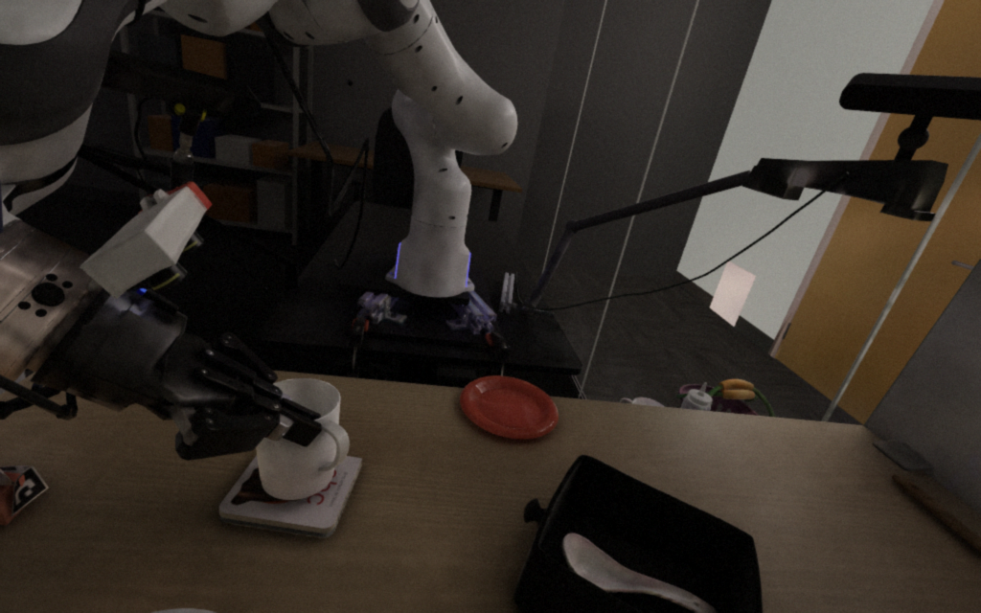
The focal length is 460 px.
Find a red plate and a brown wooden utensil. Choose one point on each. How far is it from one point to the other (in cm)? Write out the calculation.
Red plate: at (512, 418), depth ≈ 60.2 cm
Brown wooden utensil: at (920, 493), depth ≈ 59.8 cm
Offset in the image plane ≈ 54.3 cm
Depth offset = 60.2 - 59.8 = 0.4 cm
Straight-line distance = √(offset in the image plane² + depth offset²) = √(54.3² + 0.4²) = 54.3 cm
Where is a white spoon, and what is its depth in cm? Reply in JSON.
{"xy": [621, 578], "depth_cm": 39.9}
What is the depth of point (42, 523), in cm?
36.8
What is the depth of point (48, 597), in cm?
32.1
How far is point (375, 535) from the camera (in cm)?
41.1
